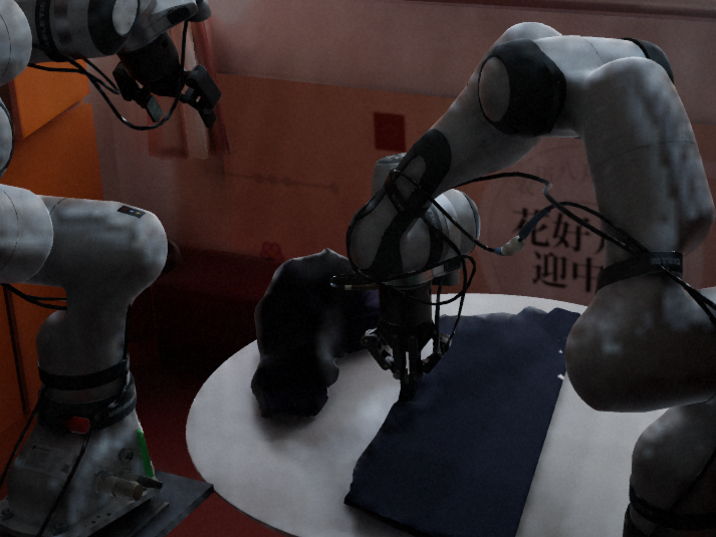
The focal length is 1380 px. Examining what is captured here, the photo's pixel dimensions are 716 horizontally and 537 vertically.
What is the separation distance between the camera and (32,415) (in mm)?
1719

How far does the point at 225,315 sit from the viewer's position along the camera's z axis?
3632 mm

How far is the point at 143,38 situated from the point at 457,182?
46.8cm

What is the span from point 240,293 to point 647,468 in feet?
7.714

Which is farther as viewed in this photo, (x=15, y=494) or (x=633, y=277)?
(x=15, y=494)

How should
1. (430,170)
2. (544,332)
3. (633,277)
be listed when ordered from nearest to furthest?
(633,277) → (430,170) → (544,332)

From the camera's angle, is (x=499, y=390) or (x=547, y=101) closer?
(x=547, y=101)

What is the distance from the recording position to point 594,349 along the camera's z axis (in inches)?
50.56

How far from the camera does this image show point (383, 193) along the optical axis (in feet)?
5.669

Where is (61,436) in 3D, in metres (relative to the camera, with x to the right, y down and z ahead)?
(-0.368, 0.208, 1.712)

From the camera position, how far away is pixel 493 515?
173.5 centimetres

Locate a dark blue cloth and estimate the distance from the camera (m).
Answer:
[452, 465], 1.838 m

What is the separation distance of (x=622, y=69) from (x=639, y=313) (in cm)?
25.5

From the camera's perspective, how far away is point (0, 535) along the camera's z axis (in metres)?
1.732

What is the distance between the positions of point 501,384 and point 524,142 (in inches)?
21.20

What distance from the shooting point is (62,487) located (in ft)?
5.514

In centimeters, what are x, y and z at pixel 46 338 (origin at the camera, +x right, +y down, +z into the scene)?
(-38.1, 8.6, 169.0)

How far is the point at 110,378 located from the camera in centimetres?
171.4
